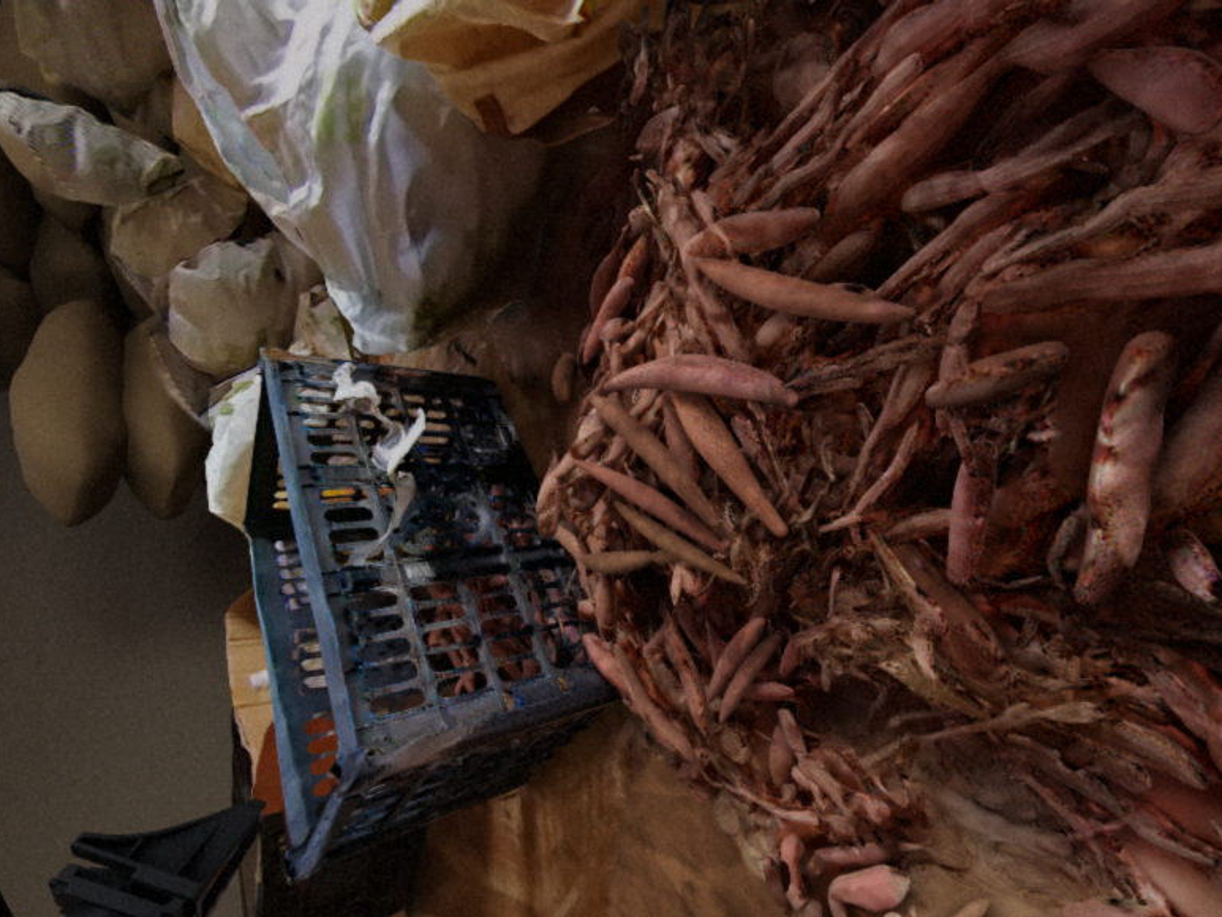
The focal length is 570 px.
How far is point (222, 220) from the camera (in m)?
1.395
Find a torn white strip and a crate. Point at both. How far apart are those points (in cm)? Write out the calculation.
Torn white strip: at (383, 454), depth ≈ 56.1 cm
Crate: at (487, 734), depth ≈ 48.3 cm
Gap in the image plane ≈ 27.1 cm
Depth gap = 56.1 − 48.3 = 7.8 cm
Total distance = √(gap in the image plane² + depth gap²) = √(27.1² + 7.8²) = 28.2 cm
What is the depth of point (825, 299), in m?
0.291
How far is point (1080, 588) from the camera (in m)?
0.251
